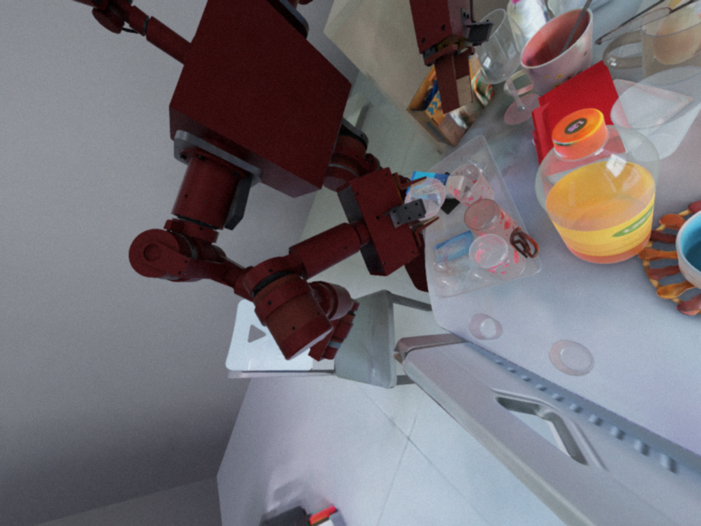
What depth does the camera see the red patterned glass at (499,257) at, in inches? No need to be exact. Looks like 15 inches.
Give me the depth of the orange juice bottle at (606,180). In inches, please. No need to be exact. Looks like 8 inches.
Is it the small clear glass at (571,353) or the spot at (593,118) that's farther from the camera? The small clear glass at (571,353) is deeper.
What depth would a depth sensor at the camera report for the spot at (512,470), in inches? No need to be exact. Its depth is about 9 inches.
